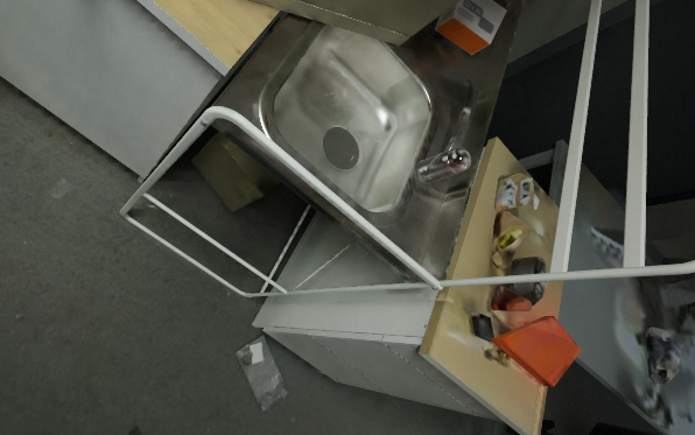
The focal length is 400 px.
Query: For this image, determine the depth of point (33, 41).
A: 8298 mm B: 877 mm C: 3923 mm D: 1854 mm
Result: B: 877 mm
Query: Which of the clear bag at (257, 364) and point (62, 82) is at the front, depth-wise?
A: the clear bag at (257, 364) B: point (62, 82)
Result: B: point (62, 82)
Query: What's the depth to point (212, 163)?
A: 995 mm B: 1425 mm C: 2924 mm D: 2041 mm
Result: B: 1425 mm
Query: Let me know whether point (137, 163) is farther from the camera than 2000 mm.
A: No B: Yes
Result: A: No
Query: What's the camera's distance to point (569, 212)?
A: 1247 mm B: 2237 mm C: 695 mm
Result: C: 695 mm
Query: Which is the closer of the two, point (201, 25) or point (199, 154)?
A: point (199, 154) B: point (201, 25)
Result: B: point (201, 25)
